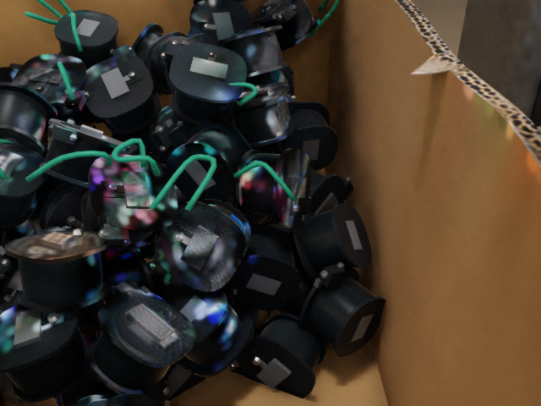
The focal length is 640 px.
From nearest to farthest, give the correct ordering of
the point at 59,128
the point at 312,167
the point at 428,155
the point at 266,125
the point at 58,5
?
the point at 428,155 → the point at 59,128 → the point at 266,125 → the point at 312,167 → the point at 58,5

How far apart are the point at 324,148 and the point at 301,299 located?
0.285ft

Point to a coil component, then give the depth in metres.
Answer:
(204, 91), 0.285 metres

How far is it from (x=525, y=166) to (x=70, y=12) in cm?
27.0

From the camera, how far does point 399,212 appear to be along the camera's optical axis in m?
0.263

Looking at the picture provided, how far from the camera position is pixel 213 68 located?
29.2 centimetres

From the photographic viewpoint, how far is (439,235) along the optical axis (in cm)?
22.1

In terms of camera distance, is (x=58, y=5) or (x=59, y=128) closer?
(x=59, y=128)

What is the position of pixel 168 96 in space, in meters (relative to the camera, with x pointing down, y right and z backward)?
(-0.068, -0.065, -0.408)

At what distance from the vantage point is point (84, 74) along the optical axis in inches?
12.53

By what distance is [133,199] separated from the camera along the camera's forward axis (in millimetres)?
249

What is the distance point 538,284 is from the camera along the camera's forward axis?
0.490ft

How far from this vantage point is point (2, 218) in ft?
0.902

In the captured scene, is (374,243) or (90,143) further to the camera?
(374,243)

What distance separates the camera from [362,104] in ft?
1.077

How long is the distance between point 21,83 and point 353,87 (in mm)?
171

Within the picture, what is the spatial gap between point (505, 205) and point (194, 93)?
158mm

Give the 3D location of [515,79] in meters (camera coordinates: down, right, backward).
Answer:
(-0.139, 0.275, -0.717)
